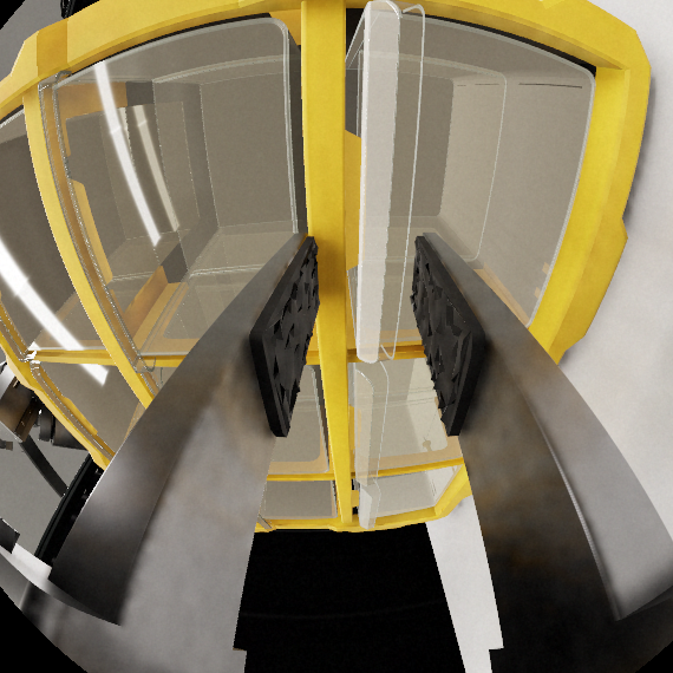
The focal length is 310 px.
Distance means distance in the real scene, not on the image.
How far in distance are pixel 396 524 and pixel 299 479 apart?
148 mm

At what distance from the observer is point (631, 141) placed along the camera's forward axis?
0.173 ft

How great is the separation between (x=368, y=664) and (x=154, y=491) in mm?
1262

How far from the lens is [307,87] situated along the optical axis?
0.058 m

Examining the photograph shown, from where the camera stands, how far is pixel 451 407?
49 mm

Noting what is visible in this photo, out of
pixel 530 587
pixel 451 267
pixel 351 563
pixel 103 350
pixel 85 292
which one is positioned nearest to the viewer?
pixel 530 587

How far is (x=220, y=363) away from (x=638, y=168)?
0.140m

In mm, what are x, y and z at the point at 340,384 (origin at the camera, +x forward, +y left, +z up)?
(128, -2, -20)

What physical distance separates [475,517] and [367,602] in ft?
3.428

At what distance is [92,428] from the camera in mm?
174

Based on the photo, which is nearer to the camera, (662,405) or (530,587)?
(530,587)

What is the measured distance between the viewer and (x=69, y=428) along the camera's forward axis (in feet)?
0.530

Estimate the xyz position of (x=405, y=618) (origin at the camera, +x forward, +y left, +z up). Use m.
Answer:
(0.748, -0.203, -0.964)

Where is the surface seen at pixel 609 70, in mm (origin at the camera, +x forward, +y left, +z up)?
(44, -85, 82)

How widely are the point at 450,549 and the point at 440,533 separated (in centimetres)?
3.7

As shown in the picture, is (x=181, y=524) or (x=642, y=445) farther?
(x=642, y=445)

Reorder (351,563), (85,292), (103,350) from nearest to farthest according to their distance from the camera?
(85,292) → (103,350) → (351,563)

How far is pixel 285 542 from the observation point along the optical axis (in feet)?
3.638

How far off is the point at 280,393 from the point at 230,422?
1.5 cm

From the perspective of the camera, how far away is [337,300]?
100 millimetres

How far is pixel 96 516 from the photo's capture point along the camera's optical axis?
0.018 meters

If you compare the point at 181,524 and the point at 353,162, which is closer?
the point at 181,524

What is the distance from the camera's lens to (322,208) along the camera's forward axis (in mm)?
80
